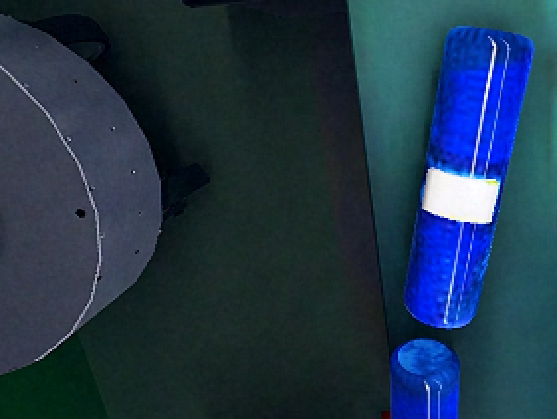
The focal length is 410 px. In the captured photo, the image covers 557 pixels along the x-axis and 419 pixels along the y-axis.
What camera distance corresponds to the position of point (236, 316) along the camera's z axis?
1.08 metres

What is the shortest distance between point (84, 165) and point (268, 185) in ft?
1.22

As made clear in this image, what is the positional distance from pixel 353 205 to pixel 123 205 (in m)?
0.42

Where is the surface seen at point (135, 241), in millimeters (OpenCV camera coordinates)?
(-194, 42, 752)

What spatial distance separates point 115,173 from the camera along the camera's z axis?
0.69 metres

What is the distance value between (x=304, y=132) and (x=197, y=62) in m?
0.24

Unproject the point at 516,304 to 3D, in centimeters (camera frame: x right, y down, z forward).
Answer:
(6.2, 2.5, 9.7)

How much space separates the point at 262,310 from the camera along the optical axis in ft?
3.46

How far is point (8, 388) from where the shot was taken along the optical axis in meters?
1.34

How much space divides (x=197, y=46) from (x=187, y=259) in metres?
0.47

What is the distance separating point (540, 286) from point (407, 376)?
40mm

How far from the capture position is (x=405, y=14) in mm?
82

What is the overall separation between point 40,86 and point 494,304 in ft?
2.18

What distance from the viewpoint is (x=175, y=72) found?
910 millimetres

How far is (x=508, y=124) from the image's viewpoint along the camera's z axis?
0.07 m

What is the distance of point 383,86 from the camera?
3.49 inches

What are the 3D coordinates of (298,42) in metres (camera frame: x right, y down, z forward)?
(0.050, -0.328, 0.810)

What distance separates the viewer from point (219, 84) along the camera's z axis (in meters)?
0.89
